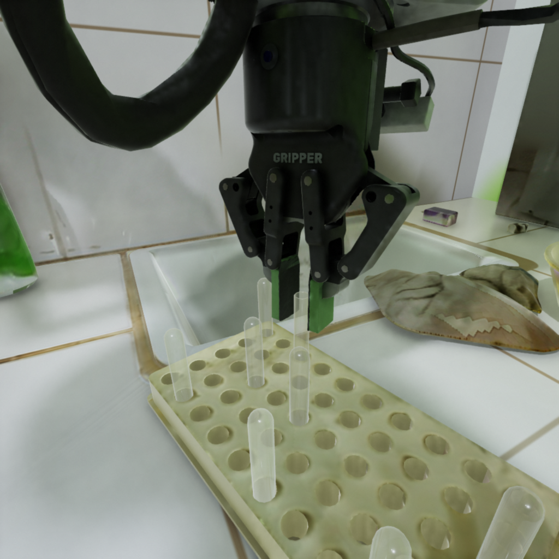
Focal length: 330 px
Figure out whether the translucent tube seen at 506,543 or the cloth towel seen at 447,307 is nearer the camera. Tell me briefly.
Looks like the translucent tube.
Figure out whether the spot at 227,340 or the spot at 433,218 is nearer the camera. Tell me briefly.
Looks like the spot at 227,340.
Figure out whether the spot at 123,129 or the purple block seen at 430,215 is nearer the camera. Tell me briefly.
Looks like the spot at 123,129.
